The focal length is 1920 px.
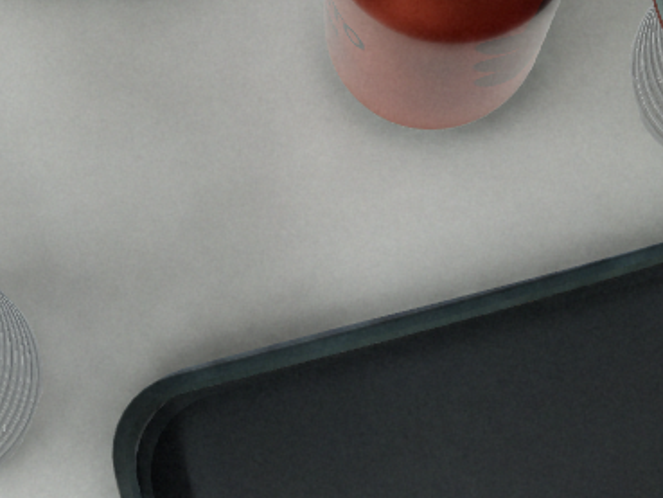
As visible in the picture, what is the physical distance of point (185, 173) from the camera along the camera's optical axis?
57.1cm

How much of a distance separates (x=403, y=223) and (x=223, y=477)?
0.299ft

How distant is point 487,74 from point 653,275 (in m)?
0.092

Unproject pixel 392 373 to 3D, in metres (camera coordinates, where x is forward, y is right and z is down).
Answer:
(0.557, 0.018, 0.036)

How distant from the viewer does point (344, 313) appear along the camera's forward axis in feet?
1.848

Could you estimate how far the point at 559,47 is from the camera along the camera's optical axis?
0.575m

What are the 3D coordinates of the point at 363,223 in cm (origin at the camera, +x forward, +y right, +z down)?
(56.7, 1.0, -0.7)

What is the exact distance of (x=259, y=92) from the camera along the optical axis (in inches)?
22.62

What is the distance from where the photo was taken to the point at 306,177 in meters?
0.570

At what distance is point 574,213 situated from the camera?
567 mm

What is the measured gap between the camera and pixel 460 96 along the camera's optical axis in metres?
0.524

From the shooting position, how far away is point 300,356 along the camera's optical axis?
1.742 feet

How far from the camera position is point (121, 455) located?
0.529 meters

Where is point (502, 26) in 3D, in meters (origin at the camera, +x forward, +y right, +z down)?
(0.465, 0.041, -0.054)
